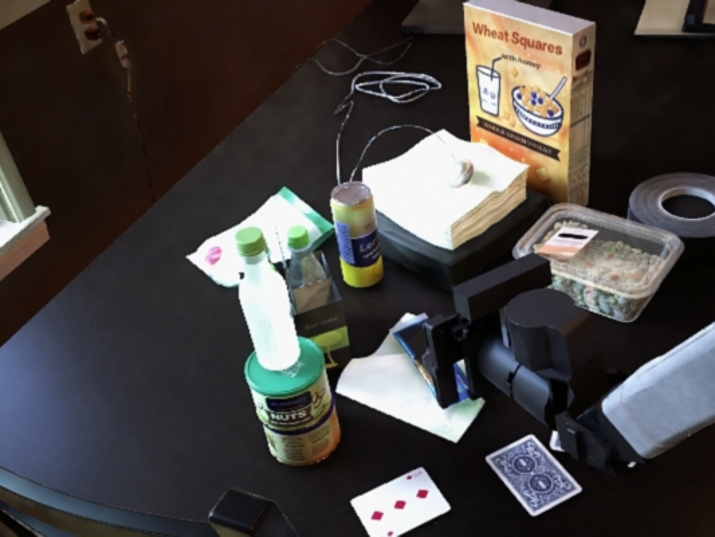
Input: please estimate depth for the surface at (696, 234)
Use cm. Leave out the unit.
Output: 108.7
Input: depth of the surface at (702, 363)
Use cm. Leave out the unit.
Output: 55.5
Input: What is the distance between the camera and the frosted bottle at (274, 318) (cm)? Leave out the unit.
Output: 82.7
Input: distance from camera to the surface at (52, 242) (cm)? Leave out the unit.
Output: 194.4
